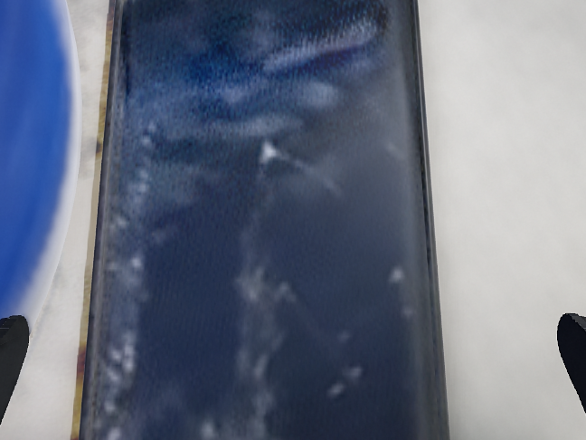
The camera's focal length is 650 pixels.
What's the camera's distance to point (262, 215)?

Roughly 6.5 inches from the viewpoint.

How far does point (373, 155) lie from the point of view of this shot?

It's 6.8 inches away.

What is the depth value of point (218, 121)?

I'd say 6.8 inches.

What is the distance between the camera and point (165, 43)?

7.1 inches.

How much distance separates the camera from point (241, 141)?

Its depth is about 6.8 inches.

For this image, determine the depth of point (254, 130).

The depth is 6.8 inches.

